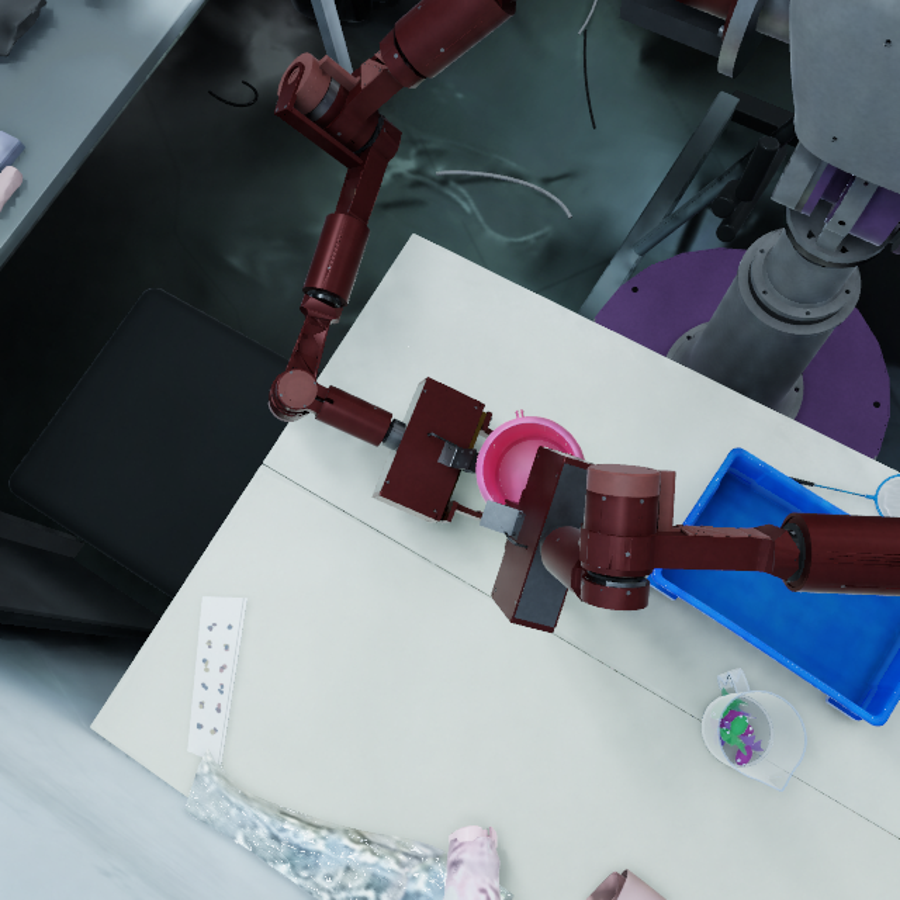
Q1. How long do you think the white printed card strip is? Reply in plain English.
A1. From one end to the other, the white printed card strip is roughly 0.199 m.

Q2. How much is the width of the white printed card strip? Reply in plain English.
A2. The white printed card strip is approximately 0.055 m in width.

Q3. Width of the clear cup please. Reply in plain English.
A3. The real-world width of the clear cup is close to 0.119 m.

